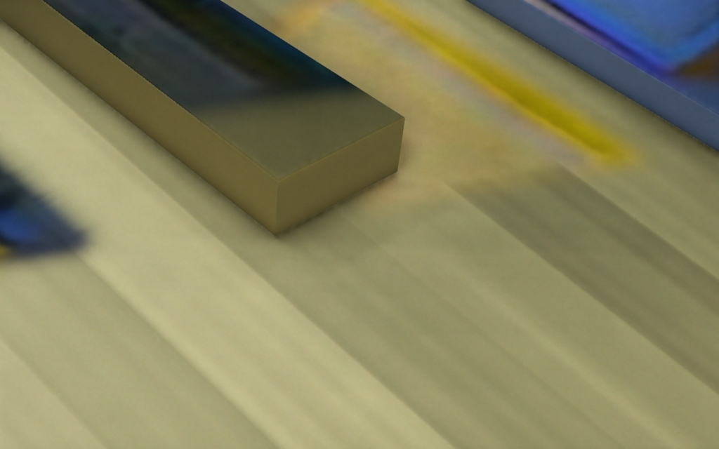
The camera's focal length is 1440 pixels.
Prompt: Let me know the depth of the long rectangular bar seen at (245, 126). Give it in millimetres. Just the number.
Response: 341

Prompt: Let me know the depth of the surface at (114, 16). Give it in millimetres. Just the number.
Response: 365

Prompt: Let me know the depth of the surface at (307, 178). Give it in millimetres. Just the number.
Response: 338

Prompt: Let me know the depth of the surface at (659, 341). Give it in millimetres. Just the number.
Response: 333

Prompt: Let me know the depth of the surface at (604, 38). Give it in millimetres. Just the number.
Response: 388

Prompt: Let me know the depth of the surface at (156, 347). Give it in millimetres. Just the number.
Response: 320

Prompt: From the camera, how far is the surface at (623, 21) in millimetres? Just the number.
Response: 394

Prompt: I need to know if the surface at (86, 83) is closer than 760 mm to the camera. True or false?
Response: true

